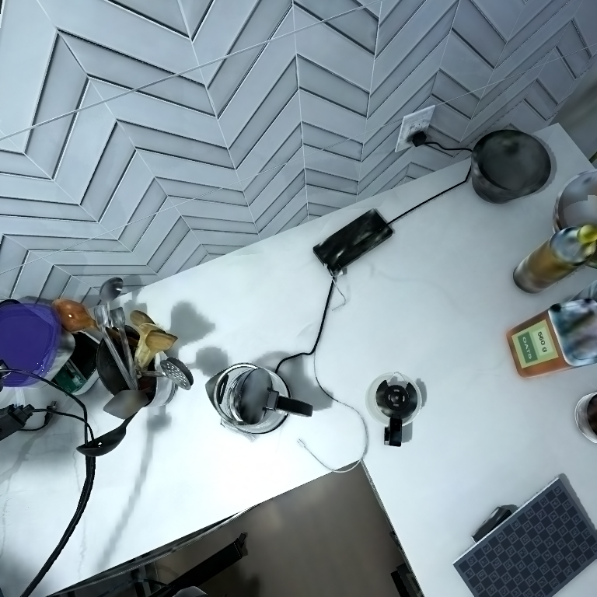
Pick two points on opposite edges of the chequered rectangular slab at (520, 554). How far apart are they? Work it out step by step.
Physical size ≈ 29.3 cm
Edge pixels: (468, 589), (582, 513)
Size in pixels = √((582 - 468)² + (589 - 513)²) = 137 px
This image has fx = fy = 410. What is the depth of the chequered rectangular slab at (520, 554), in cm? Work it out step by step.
Depth = focal length × physical size / size in pixels = 410 × 29.3 / 137 = 87.7 cm
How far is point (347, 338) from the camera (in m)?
1.066
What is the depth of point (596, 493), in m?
0.923
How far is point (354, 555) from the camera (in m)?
1.711
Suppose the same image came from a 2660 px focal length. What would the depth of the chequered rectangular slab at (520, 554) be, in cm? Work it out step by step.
Depth = focal length × physical size / size in pixels = 2660 × 29.3 / 137 = 568.9 cm
